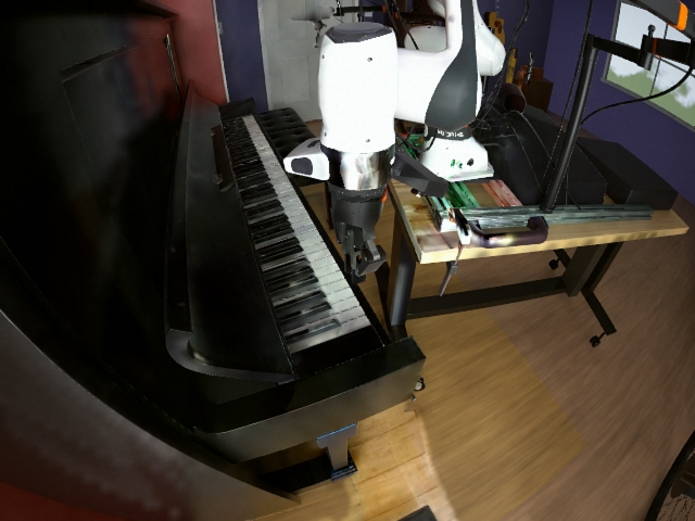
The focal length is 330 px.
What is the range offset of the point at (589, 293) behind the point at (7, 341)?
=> 123.0 cm
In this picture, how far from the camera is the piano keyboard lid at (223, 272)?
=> 47.1 cm
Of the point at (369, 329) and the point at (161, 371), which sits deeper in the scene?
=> the point at (369, 329)
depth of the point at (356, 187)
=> 35.6 cm
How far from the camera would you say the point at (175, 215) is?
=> 40.5 cm
